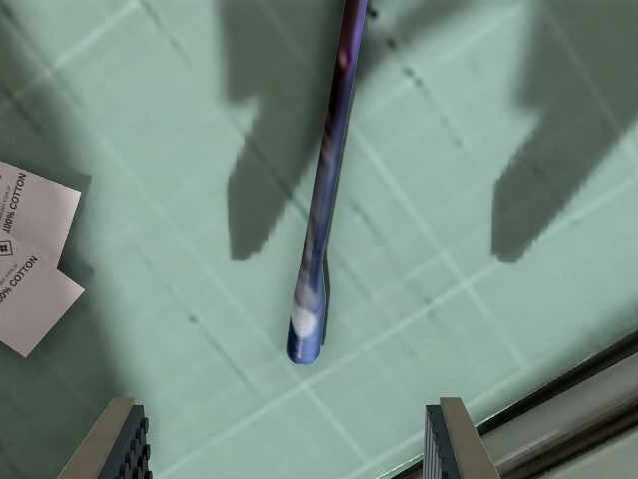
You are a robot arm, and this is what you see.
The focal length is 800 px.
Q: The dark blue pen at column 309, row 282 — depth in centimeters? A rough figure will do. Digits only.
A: 20
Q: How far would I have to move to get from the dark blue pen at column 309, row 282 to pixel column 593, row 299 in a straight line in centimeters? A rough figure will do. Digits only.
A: 7
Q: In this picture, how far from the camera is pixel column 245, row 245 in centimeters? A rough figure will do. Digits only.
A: 20
